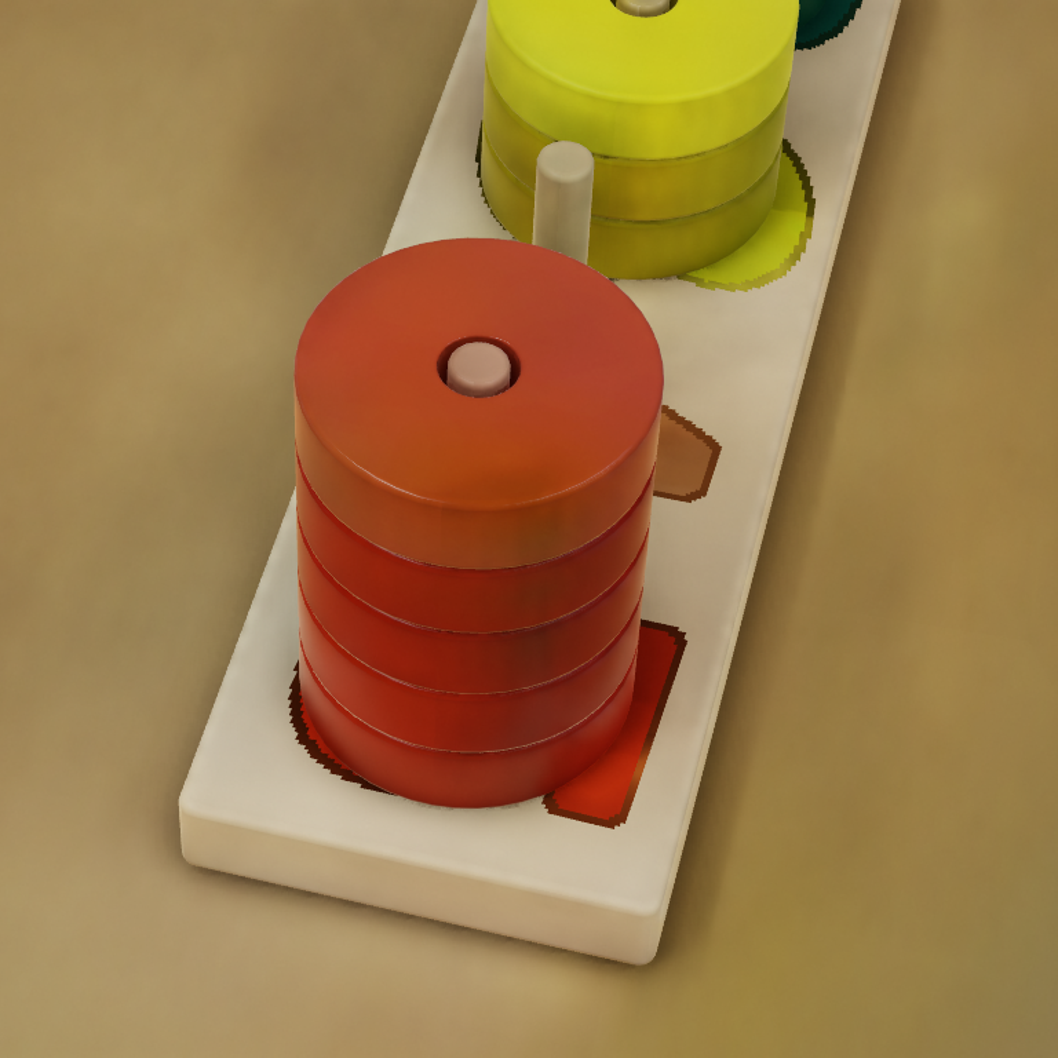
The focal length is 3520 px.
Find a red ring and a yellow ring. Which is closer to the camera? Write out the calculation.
Red ring: pixel (542, 477), depth ~ 34.5 cm
Yellow ring: pixel (728, 171), depth ~ 42.3 cm
Comparison: 34.5 < 42.3
Closer to the camera: red ring
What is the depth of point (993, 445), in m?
0.43
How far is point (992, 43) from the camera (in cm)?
47.8
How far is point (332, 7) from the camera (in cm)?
48.3
